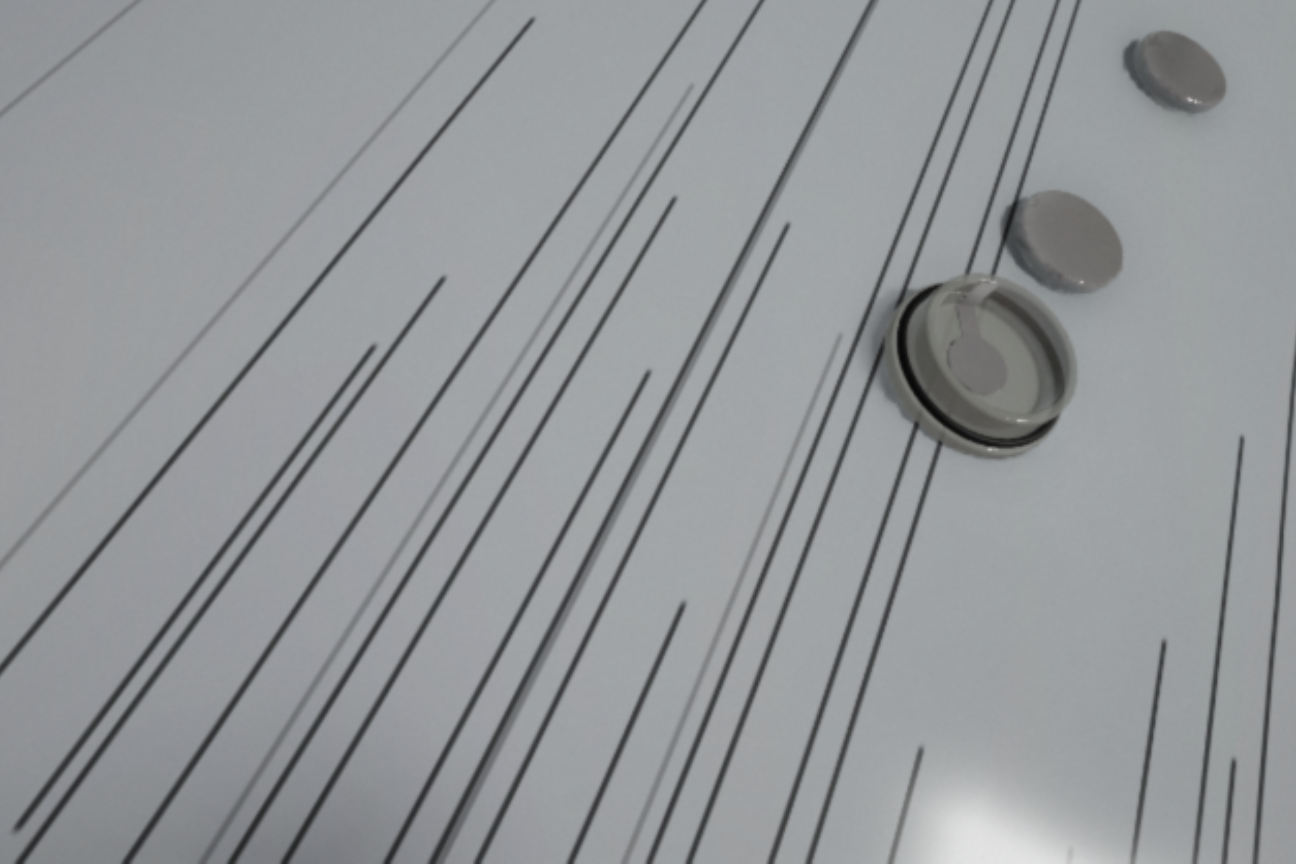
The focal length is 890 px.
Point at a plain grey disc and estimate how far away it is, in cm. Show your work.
Position in the image: (1168, 71)
Edges: (1145, 37), (1215, 107)
Size in pixels = sqrt((1215 - 1145)^2 + (107 - 37)^2) = 99 px
Actual size ≈ 2.0 cm
Distance from the camera = focal length * actual size / size in pixels = 890 * 2.0 / 99 = 18.0 cm
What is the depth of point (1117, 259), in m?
0.15
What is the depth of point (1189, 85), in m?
0.18
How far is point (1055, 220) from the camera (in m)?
0.15
